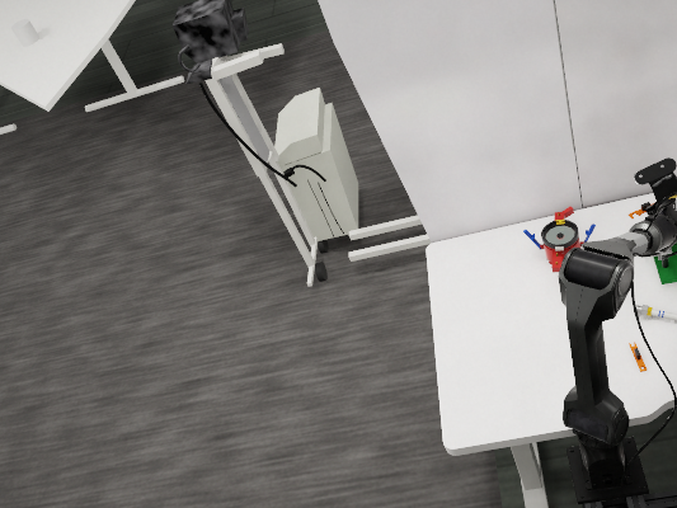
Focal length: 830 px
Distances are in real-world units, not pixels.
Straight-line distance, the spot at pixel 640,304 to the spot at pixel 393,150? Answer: 0.63 m
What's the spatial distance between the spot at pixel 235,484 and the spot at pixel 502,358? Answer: 1.26 m
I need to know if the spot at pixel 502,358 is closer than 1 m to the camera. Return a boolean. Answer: false
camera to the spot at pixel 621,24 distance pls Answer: 1.65 m
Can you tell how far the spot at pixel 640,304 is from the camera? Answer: 1.73 m
